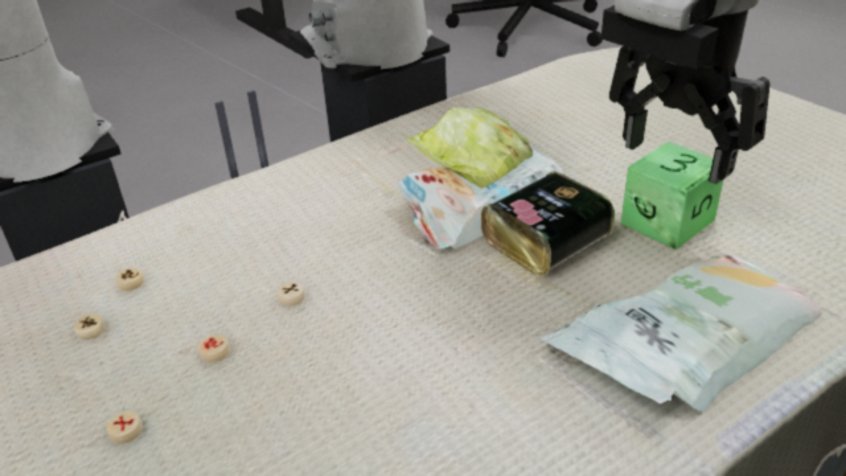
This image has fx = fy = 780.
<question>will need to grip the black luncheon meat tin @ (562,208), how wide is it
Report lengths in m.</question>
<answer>0.111m</answer>
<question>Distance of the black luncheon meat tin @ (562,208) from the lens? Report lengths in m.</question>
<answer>0.744m</answer>
